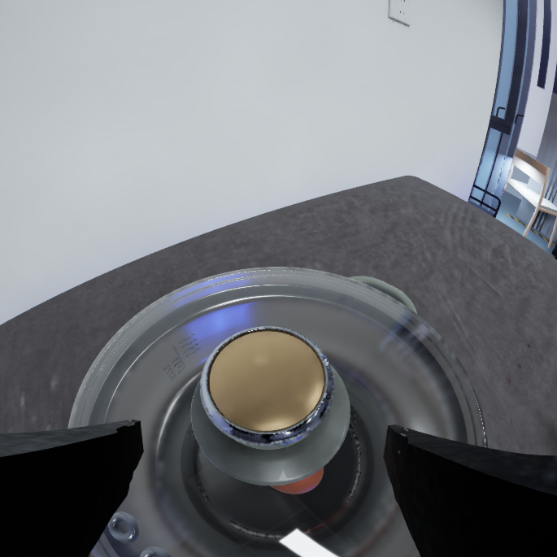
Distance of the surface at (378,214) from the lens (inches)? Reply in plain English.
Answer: In this image, the depth of the surface at (378,214) is roughly 22.0 in.
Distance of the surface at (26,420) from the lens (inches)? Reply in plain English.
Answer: In this image, the depth of the surface at (26,420) is roughly 8.5 in.
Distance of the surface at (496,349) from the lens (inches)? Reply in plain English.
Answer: In this image, the depth of the surface at (496,349) is roughly 11.5 in.
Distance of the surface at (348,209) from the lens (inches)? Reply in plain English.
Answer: In this image, the depth of the surface at (348,209) is roughly 22.5 in.
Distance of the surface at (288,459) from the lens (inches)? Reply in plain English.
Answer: In this image, the depth of the surface at (288,459) is roughly 3.4 in.
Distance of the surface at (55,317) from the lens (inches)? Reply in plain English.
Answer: In this image, the depth of the surface at (55,317) is roughly 13.7 in.
